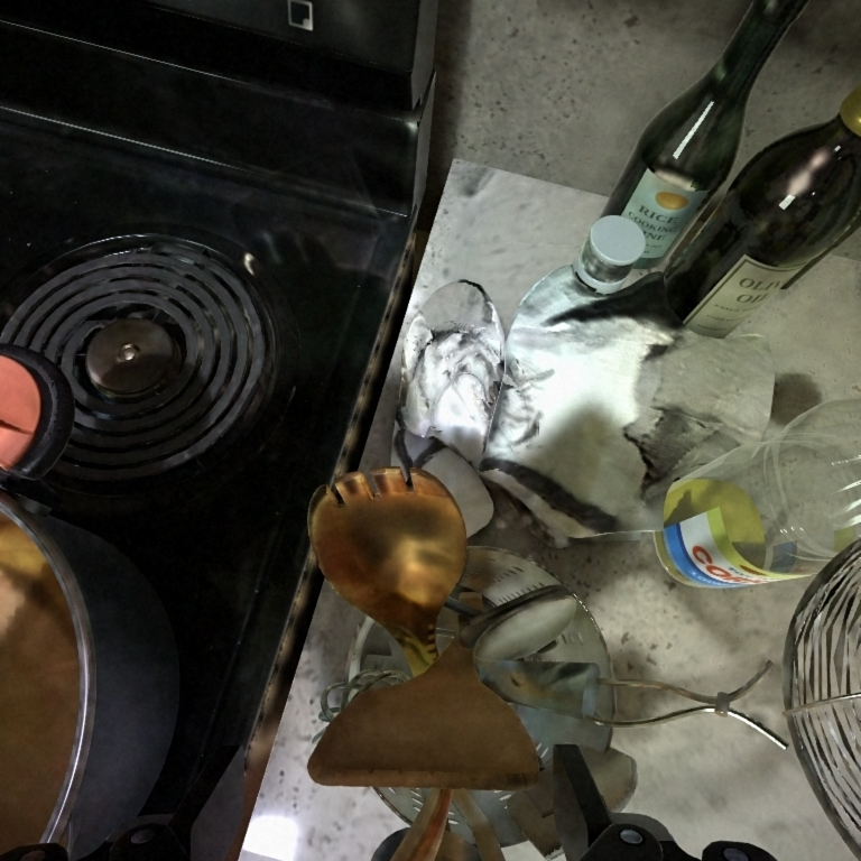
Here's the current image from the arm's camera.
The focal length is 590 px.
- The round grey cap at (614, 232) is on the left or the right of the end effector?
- Right.
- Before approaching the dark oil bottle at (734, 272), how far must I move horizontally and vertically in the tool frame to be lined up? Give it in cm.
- 22.3 cm to the right; 21.3 cm up.
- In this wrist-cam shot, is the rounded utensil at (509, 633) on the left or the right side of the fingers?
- Right.
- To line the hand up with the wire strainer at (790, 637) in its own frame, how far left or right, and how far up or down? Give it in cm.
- 15.1 cm to the right; 1.7 cm up.
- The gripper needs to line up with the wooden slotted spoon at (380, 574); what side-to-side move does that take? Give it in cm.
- 1.2 cm to the left.
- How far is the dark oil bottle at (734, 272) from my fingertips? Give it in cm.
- 38.8 cm.
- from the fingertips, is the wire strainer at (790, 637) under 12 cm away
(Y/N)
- N.
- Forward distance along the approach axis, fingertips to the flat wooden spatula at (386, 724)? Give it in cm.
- 0.5 cm.
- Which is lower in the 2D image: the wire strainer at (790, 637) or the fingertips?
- The fingertips.
